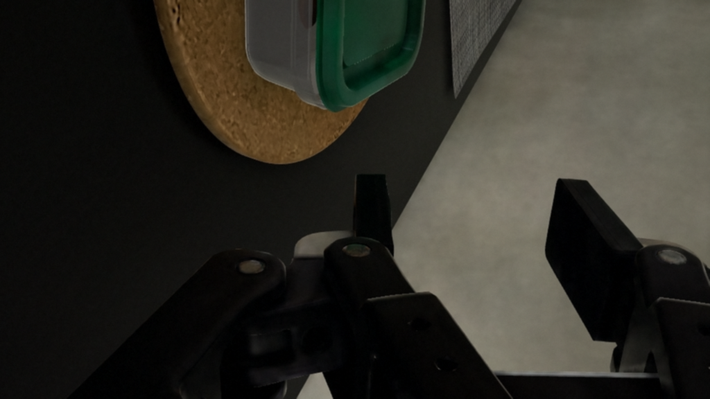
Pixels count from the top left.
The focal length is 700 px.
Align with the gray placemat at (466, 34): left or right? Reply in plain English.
To grasp the gray placemat at (466, 34), the jaws have to slide right.

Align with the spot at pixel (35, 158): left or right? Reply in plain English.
To grasp the spot at pixel (35, 158), the jaws have to slide left.

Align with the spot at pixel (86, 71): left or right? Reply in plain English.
To grasp the spot at pixel (86, 71), the jaws have to slide left.

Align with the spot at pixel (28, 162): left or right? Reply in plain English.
To grasp the spot at pixel (28, 162), the jaws have to slide left.

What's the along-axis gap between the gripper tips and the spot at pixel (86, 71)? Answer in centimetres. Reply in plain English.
Measured along the approach axis, the fingertips are short of the spot at pixel (86, 71) by 4.0 cm.

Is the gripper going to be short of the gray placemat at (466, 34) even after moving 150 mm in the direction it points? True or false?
true

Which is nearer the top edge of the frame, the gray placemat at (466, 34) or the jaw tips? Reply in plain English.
The gray placemat at (466, 34) is nearer the top of the frame than the jaw tips.

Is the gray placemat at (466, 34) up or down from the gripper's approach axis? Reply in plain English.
For pointing at the gray placemat at (466, 34), the required vertical shift in the end effector's frame is down.

